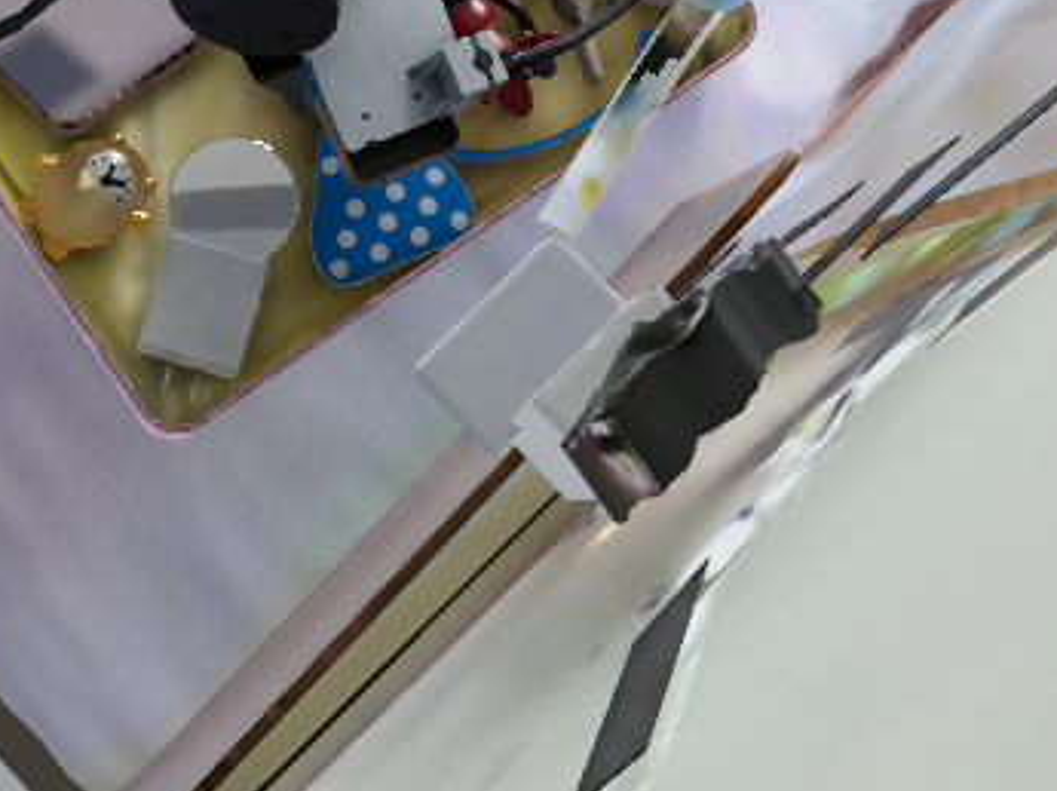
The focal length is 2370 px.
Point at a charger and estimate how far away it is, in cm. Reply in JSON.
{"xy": [240, 225], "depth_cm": 96.9}
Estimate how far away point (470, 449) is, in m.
0.875
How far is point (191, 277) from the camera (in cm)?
95.3
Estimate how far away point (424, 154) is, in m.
0.852
